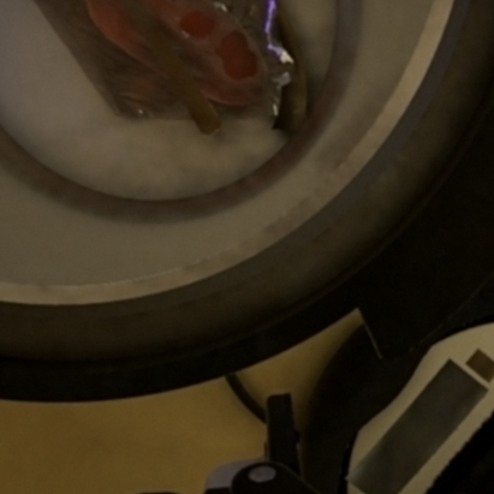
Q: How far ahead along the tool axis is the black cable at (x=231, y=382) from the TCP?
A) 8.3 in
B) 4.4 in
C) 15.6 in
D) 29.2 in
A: A
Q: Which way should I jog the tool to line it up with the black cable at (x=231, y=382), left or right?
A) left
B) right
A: A
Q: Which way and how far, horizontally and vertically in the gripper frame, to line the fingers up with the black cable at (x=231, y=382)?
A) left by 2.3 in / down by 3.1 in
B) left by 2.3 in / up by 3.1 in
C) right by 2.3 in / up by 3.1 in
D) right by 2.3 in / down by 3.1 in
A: A
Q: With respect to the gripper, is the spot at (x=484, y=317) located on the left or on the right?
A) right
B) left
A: A
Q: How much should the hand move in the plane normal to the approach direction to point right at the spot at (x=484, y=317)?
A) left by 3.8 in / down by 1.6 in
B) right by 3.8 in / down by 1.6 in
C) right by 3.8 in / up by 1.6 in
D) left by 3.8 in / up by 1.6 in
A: B
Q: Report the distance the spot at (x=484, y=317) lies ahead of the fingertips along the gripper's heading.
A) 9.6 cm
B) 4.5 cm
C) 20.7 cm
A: C
